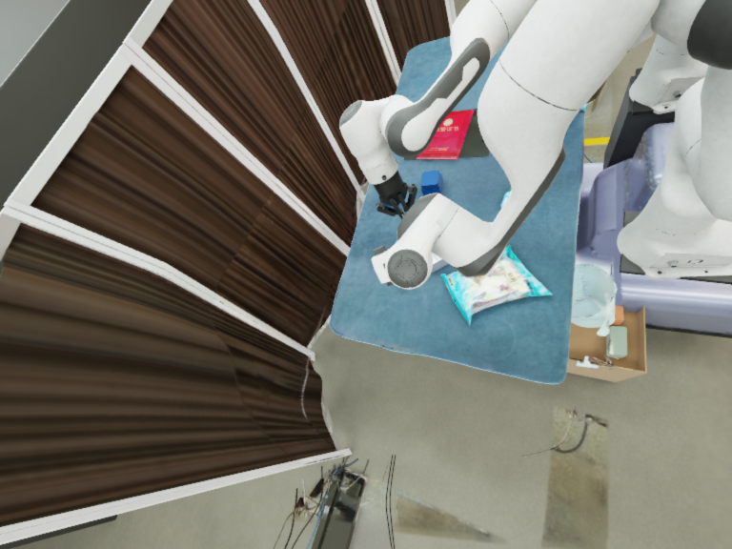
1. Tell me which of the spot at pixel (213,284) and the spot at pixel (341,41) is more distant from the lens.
The spot at pixel (341,41) is deeper.
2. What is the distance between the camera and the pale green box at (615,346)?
1.005 m.
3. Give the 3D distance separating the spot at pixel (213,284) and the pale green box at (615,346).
Best guess: 1.380 m.
